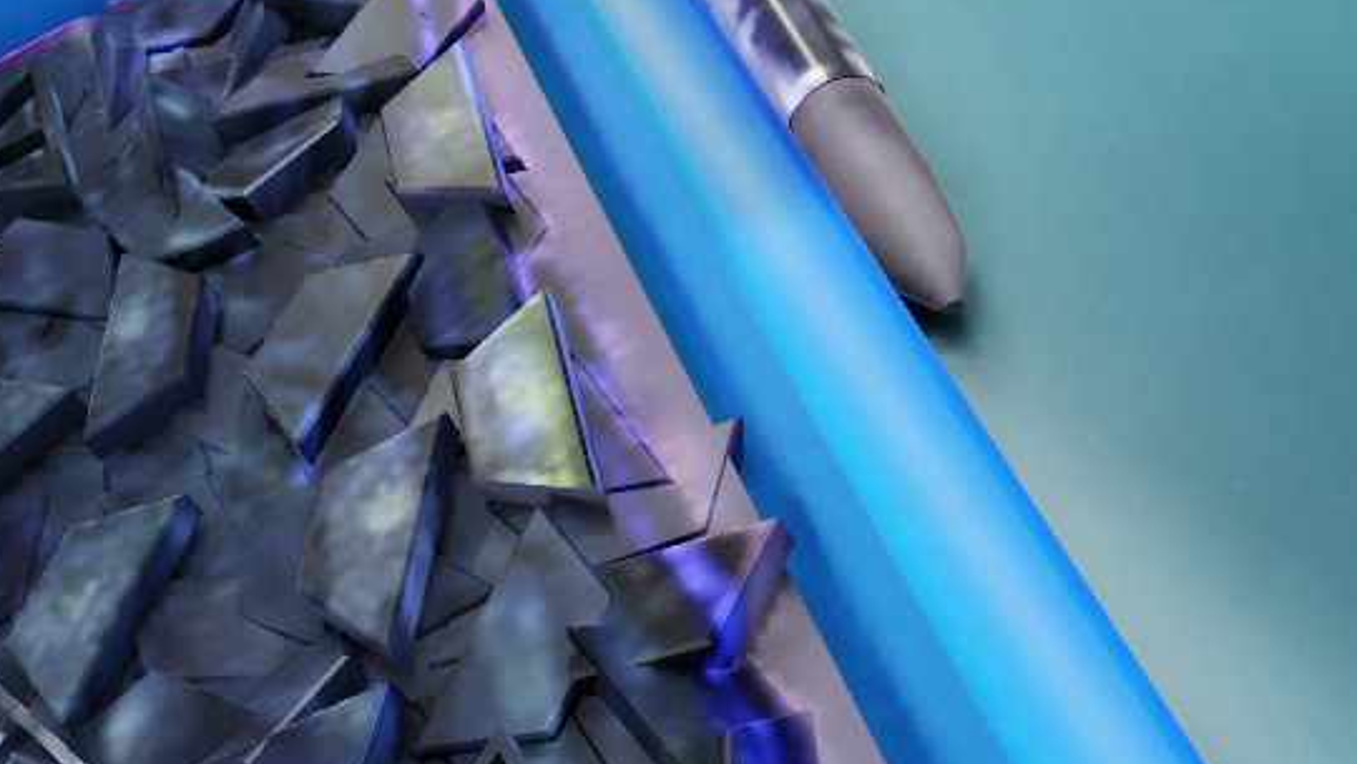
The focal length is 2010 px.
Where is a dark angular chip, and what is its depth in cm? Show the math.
Location: (111, 609)
Edge pixels: (42, 695), (142, 505)
Span in the image = √((142 - 42)² + (695 - 505)²) = 215 px
True span ≈ 2.0 cm
Depth = focal length · true span / span in the image = 2010 · 2.0 / 215 = 18.7 cm
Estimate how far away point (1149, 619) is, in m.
0.164
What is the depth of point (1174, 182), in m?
0.190
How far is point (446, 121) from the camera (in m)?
0.212
